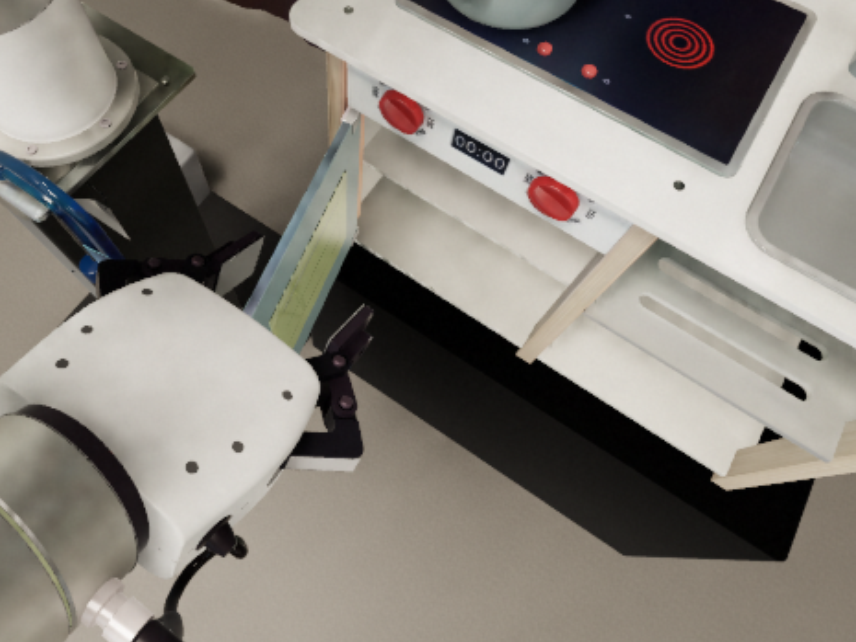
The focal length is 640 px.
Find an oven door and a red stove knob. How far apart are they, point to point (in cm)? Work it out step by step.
Oven door: pixel (334, 183), depth ≈ 57.2 cm
Red stove knob: pixel (409, 120), depth ≈ 50.3 cm
Difference across the image ≈ 7.5 cm
Depth difference = 57.2 - 50.3 = 6.9 cm
Total distance = sqrt(difference across the image^2 + depth difference^2) = sqrt(7.5^2 + 6.9^2) = 10.2 cm
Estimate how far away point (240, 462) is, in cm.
24.7
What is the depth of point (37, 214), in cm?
46.9
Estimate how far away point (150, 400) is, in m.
0.250
